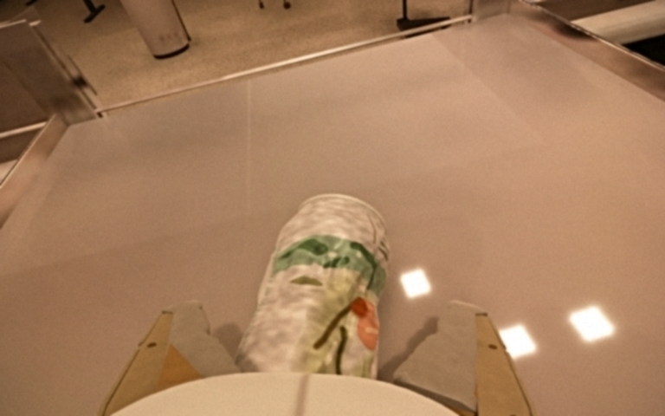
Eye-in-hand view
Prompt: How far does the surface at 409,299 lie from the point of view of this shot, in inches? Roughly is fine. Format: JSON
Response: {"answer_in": 8}

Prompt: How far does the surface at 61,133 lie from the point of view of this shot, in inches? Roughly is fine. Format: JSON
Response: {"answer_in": 17}

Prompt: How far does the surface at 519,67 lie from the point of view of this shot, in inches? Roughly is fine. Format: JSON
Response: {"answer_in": 14}

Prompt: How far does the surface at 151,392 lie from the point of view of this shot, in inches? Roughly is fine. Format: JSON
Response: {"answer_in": 3}

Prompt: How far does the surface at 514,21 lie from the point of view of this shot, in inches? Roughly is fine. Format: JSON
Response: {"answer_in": 17}

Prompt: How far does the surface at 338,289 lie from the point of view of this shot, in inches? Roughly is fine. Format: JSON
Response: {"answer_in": 6}

